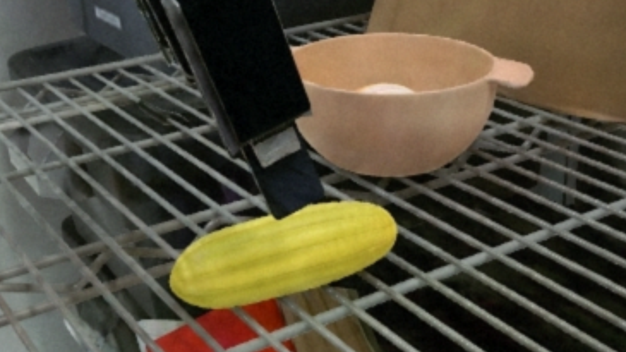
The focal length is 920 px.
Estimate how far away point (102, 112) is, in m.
1.02
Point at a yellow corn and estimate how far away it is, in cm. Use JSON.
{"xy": [350, 237], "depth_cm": 38.4}
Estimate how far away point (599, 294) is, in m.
1.01
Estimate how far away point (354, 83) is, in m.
0.58
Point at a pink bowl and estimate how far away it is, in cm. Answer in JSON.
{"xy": [378, 134], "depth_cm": 47.1}
